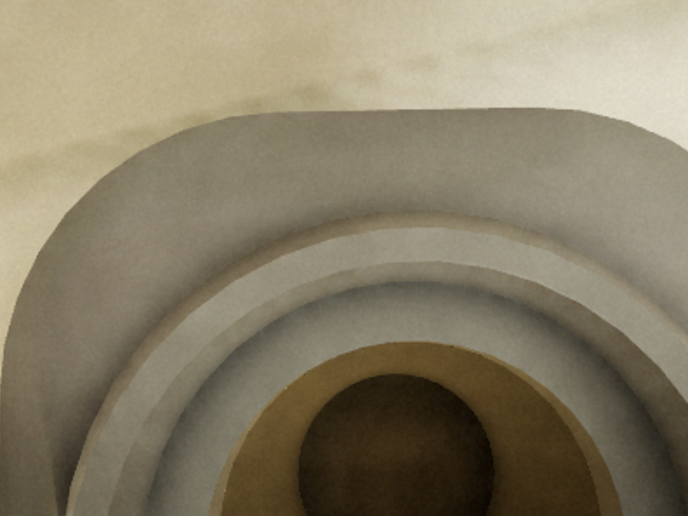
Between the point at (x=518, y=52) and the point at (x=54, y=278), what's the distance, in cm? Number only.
10.5
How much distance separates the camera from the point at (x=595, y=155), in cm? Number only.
10.1
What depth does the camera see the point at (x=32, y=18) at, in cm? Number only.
12.1
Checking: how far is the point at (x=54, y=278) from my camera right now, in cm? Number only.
10.2
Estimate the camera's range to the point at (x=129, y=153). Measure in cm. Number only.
18.0
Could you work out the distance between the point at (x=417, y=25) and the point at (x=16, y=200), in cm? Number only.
7.9
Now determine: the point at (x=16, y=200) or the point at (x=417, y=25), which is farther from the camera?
point at (x=16, y=200)
